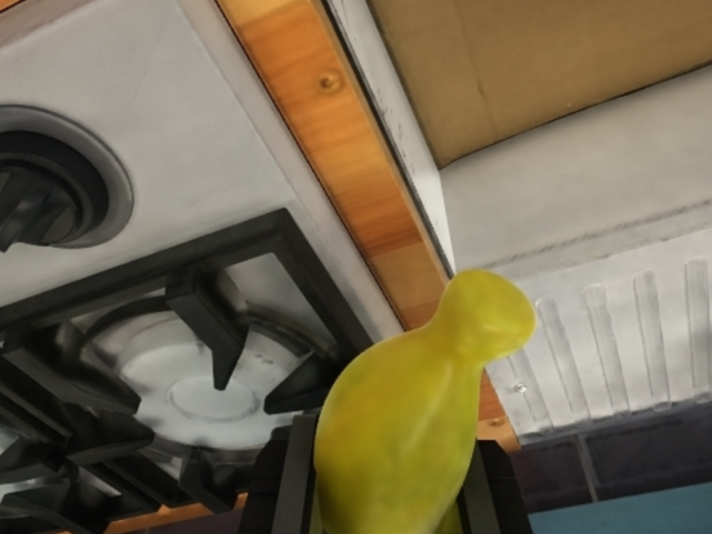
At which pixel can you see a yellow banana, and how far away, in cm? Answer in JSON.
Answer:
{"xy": [368, 427], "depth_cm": 10.0}

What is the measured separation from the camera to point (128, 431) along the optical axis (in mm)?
234

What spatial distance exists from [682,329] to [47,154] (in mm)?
238

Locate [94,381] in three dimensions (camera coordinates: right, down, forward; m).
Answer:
(-0.095, 0.041, 0.212)

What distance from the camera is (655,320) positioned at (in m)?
0.234

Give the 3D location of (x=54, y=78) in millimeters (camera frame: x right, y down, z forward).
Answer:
(-77, -48, 147)

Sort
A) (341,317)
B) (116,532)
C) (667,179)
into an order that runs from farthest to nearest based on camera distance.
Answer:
(116,532)
(667,179)
(341,317)

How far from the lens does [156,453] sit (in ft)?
0.899

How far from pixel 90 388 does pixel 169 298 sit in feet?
0.204

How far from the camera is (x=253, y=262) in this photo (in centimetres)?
19.0

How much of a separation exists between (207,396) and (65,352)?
5.5cm

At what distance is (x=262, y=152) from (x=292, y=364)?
0.092 meters

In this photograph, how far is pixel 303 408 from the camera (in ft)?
0.700

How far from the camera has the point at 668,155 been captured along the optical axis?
23.4cm

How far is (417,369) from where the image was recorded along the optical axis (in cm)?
9.7

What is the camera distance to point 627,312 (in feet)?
0.748

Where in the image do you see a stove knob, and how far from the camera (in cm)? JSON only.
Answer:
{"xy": [30, 210], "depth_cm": 14.9}

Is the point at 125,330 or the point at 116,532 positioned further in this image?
the point at 116,532

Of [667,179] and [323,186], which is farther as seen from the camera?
[667,179]
